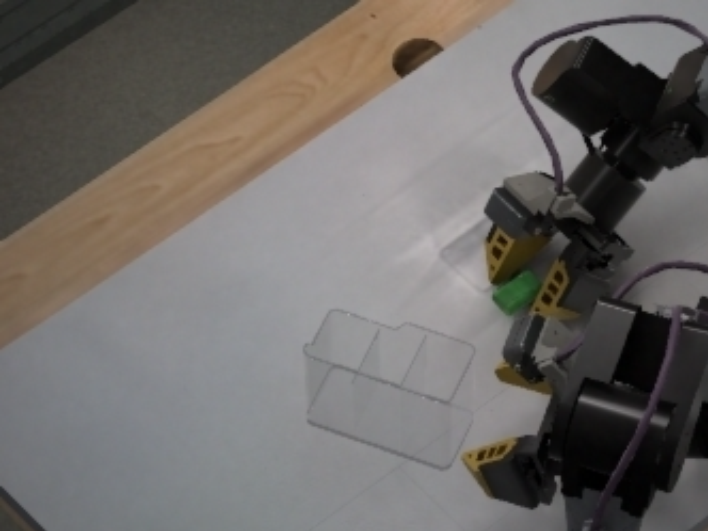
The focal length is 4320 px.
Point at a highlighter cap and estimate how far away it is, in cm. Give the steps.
Pixel: (527, 288)
Endpoints: (498, 307), (538, 279)
Size in the image = √((538 - 498)² + (307 - 279)²) = 49 px
Actual size ≈ 4.2 cm
Distance = focal length × actual size / size in the image = 4320 × 4.2 / 49 = 370.3 cm
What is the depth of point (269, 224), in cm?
363.1
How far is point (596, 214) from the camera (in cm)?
354.2
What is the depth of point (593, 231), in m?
3.526
